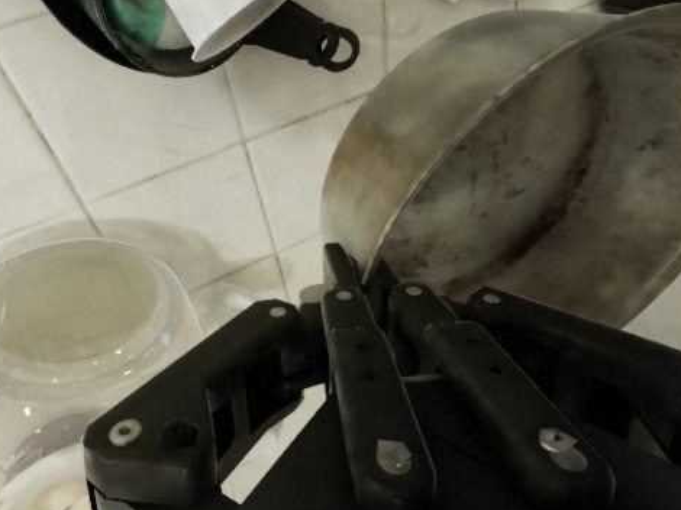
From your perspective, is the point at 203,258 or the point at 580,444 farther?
the point at 203,258

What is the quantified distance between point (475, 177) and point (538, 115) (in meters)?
0.036

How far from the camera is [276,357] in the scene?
0.120 m

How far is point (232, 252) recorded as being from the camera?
369 millimetres

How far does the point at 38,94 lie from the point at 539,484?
26.9 centimetres

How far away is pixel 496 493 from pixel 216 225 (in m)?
0.295

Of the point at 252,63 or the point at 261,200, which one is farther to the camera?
the point at 261,200

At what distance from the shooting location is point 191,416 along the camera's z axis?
0.283 feet

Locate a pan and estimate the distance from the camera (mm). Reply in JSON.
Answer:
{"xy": [588, 165], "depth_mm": 241}

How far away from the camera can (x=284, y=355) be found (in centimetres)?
11.9

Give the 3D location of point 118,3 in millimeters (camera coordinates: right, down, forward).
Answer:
(-87, -98, 168)

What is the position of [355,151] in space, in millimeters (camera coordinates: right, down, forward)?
(4, -36, 161)

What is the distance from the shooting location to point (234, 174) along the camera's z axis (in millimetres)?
323

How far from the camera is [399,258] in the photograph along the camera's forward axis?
0.758ft

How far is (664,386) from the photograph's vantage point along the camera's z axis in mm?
101

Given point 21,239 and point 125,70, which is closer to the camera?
point 125,70

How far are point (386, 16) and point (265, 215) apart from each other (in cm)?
16.4

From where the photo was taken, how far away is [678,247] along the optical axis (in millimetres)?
221
